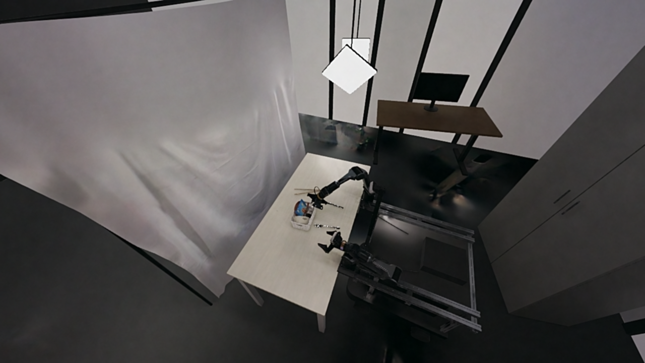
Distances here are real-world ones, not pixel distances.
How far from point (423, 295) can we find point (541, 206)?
4.108 feet

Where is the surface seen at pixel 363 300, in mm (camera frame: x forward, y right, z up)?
(1747, 341, -989)

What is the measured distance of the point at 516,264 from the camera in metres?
1.818

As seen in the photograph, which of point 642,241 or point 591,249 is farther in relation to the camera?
point 591,249

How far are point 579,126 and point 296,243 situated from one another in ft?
7.012

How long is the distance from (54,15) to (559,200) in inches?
111.50

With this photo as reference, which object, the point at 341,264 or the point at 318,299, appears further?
the point at 341,264

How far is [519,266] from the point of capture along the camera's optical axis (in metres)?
1.778

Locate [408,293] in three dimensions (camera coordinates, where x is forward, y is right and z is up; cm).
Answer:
(132.6, 54.1, -70.7)

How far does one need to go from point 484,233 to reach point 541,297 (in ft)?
2.709

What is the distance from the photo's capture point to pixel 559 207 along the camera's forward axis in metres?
1.512

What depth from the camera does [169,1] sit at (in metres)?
1.040

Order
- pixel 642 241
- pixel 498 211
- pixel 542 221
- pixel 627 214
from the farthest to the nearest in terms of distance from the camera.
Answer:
1. pixel 498 211
2. pixel 542 221
3. pixel 627 214
4. pixel 642 241

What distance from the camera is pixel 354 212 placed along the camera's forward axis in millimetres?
1738

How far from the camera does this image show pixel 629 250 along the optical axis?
43.48 inches

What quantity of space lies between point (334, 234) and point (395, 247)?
1.821ft

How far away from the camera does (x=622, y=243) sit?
1.137 m

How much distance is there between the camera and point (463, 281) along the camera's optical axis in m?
1.311

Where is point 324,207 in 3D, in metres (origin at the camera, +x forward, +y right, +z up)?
(1.778, 0.015, -0.219)

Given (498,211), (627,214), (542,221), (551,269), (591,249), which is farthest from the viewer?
(498,211)

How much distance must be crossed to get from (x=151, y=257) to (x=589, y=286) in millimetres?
2694

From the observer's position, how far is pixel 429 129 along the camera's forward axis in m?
2.666

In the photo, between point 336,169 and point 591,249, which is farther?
point 336,169
